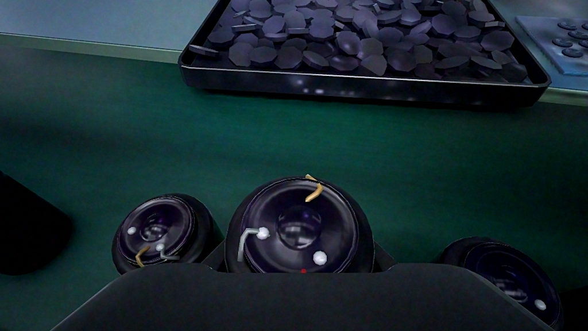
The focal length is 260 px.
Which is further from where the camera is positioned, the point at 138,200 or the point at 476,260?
the point at 138,200

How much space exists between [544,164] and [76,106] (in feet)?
2.015

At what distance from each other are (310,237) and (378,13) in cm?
46.2

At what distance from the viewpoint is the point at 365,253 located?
0.338 feet

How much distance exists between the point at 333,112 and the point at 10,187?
1.088ft

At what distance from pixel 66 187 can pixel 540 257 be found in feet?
1.595

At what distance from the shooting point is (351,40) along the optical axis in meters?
0.368

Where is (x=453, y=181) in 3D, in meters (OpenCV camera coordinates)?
(0.178, 0.018, 0.293)

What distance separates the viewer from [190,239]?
0.171 metres

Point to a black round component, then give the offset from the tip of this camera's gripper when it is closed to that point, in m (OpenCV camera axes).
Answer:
(142,222), offset (-0.096, -0.005, 0.029)

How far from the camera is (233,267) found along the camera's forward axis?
0.330 ft

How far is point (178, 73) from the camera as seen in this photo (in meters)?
0.424

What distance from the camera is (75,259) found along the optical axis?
0.243 m

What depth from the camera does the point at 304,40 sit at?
0.385 m

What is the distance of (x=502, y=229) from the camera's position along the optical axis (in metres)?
0.259

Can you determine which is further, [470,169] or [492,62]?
[492,62]

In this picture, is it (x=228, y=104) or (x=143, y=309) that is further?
(x=228, y=104)

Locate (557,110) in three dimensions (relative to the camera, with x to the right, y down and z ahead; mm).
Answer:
(366, -77, 365)
